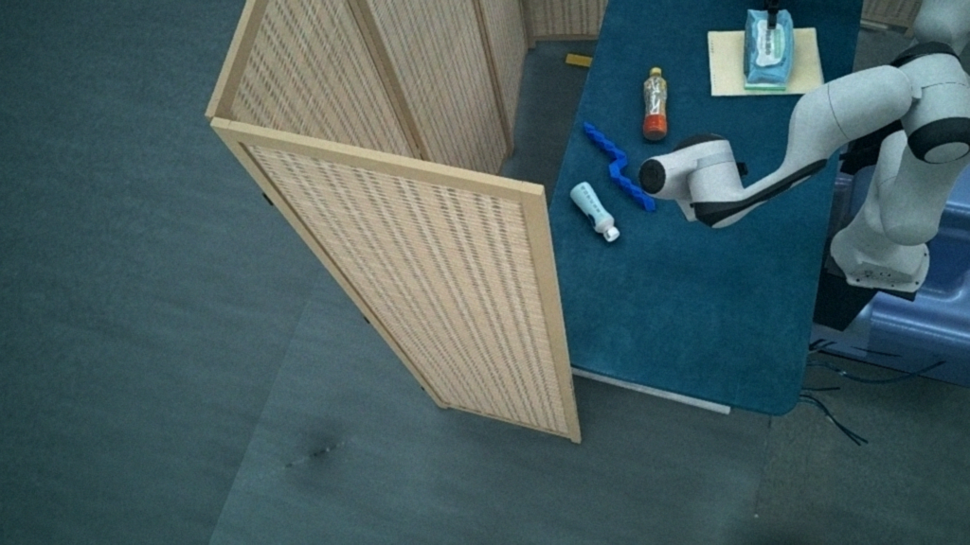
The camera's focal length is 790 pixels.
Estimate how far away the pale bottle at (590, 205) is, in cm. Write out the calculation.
Actual size ≈ 14.6 cm
Edges: (576, 185), (607, 229)
Apparent size = √((607 − 576)² + (229 − 185)²) = 54 px
Depth = focal length × actual size / apparent size = 790 × 14.6 / 54 = 213.6 cm
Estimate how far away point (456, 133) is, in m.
2.409
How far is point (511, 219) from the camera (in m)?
1.151
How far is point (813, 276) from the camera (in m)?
1.944
